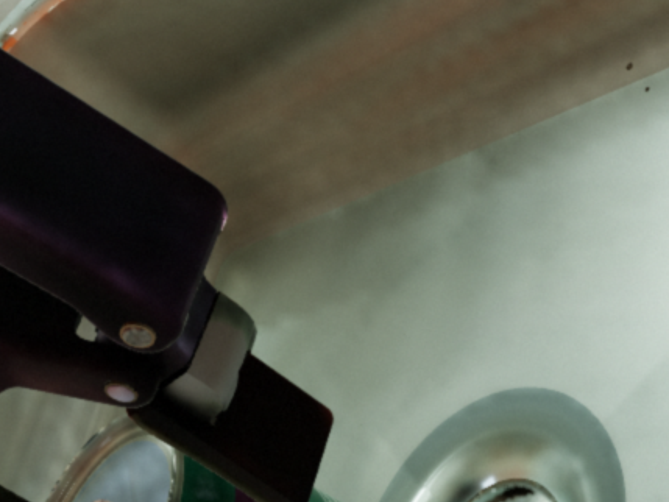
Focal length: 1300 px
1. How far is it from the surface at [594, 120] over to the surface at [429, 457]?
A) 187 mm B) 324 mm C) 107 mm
C
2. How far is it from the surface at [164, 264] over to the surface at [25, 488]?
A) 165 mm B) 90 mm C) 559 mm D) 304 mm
D
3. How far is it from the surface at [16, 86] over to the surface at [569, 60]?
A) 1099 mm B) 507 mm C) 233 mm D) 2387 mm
C
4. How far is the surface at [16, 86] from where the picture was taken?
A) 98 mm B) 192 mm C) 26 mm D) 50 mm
B
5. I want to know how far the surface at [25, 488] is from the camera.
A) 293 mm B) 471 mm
B
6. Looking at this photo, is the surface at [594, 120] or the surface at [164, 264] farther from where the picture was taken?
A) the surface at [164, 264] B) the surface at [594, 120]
B
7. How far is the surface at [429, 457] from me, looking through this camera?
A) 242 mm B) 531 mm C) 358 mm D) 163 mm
C
